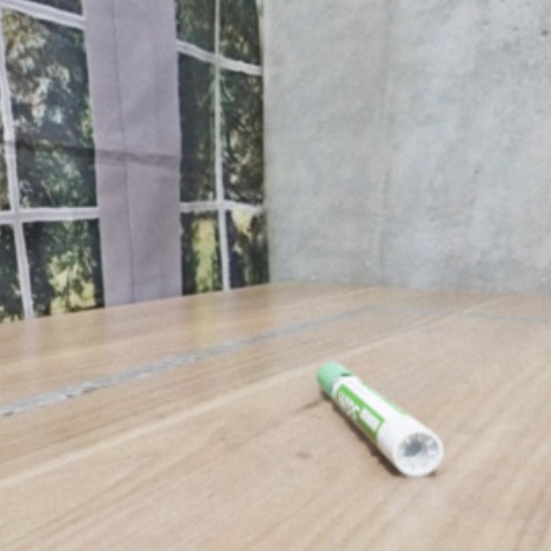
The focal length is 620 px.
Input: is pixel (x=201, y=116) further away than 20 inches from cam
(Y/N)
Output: Y
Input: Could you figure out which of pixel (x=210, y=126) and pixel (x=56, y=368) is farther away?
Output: pixel (x=210, y=126)
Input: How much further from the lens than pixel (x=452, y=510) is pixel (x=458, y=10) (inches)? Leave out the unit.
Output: 26.8
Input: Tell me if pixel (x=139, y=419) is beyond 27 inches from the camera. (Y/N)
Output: N
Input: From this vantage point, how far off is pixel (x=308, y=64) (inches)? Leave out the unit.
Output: 39.0
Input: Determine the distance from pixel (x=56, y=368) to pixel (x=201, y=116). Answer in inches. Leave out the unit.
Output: 22.6
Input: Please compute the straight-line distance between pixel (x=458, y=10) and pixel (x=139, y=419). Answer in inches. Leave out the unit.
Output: 30.3
